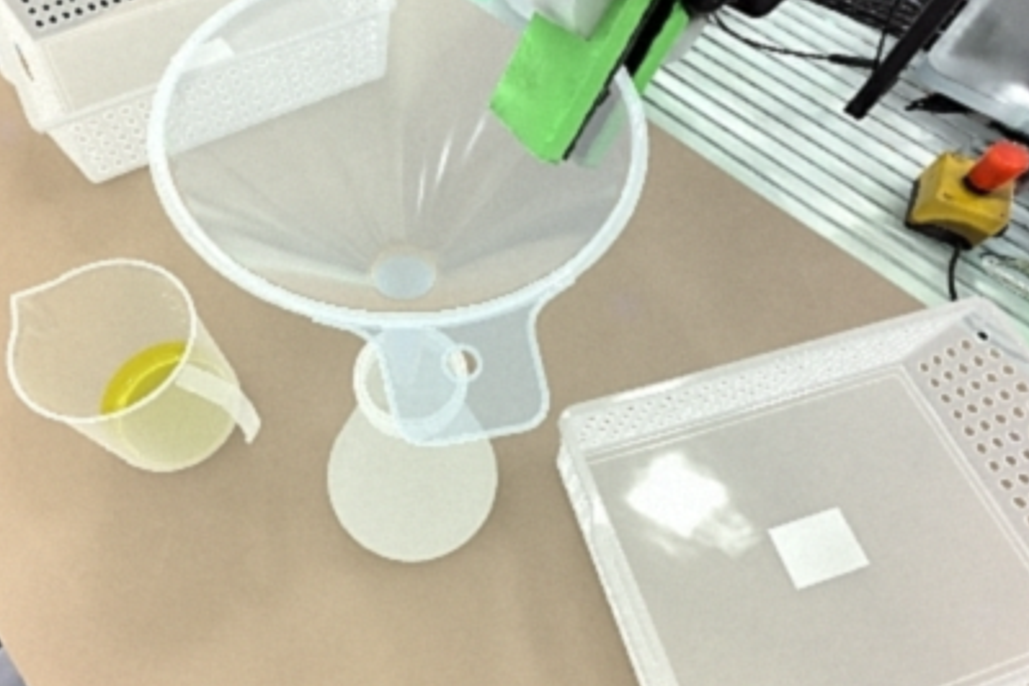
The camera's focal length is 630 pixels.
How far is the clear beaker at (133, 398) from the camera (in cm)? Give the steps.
Real size: about 12.9 cm
Opposite edges: (82, 268), (163, 471)
Size in pixels = sqrt((163 - 82)^2 + (471 - 268)^2) = 219 px
Distance = focal length * real size / size in pixels = 630 * 12.9 / 219 = 37.1 cm
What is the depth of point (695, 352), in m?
0.45
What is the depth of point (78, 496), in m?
0.39
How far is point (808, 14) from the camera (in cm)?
83.5
